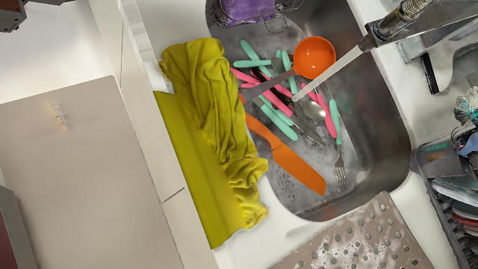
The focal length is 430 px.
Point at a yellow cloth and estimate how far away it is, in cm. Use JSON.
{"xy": [201, 124], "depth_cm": 71.4}
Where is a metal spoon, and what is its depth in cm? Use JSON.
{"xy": [310, 107], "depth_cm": 99.7}
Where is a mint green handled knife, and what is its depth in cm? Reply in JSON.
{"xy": [275, 119], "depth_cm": 97.1}
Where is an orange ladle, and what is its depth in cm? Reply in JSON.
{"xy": [307, 51], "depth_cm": 101.2}
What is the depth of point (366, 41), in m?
0.62
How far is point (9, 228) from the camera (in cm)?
115.6
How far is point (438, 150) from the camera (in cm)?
74.2
